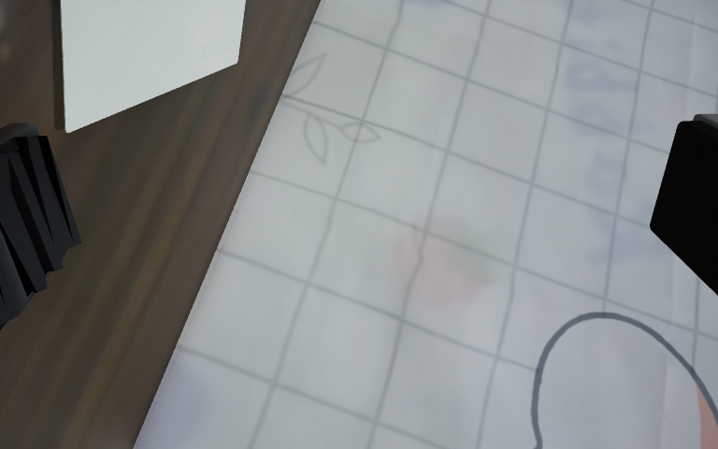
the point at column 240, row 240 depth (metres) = 0.38
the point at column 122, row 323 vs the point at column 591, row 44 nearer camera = point at column 122, row 323
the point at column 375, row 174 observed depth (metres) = 0.41
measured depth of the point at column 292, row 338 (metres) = 0.36
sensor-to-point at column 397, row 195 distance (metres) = 0.40
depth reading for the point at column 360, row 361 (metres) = 0.36
